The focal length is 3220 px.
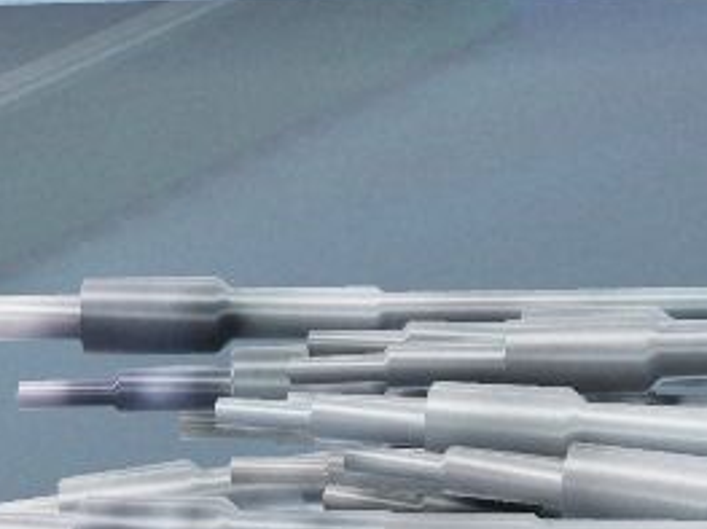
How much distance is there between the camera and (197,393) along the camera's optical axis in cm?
29.1

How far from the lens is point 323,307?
0.294 meters

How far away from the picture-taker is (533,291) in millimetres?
296

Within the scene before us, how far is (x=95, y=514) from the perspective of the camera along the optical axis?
0.276 meters

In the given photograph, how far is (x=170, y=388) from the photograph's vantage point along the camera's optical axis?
291mm

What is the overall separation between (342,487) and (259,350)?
0.017 metres

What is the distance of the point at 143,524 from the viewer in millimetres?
274

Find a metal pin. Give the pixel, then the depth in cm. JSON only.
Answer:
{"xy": [654, 428], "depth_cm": 27.4}

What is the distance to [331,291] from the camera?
295 mm

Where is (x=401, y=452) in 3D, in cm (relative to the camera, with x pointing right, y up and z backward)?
(0.4, -1.6, -27.6)

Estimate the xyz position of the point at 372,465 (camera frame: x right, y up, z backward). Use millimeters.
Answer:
(2, -17, -276)

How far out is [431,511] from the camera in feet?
0.914
